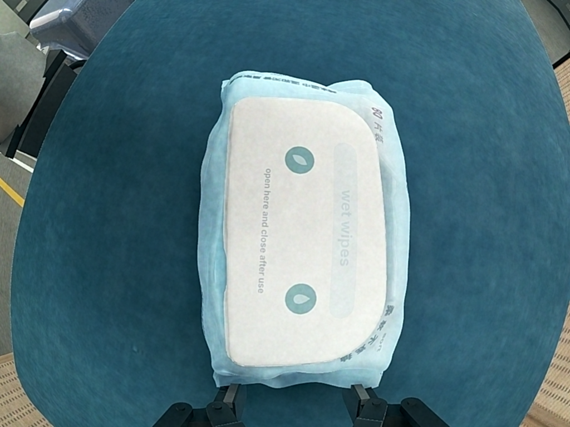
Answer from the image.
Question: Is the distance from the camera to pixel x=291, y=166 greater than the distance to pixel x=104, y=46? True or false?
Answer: False.

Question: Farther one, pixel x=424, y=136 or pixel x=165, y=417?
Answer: Pixel x=424, y=136.

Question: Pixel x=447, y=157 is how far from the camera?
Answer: 179 mm.

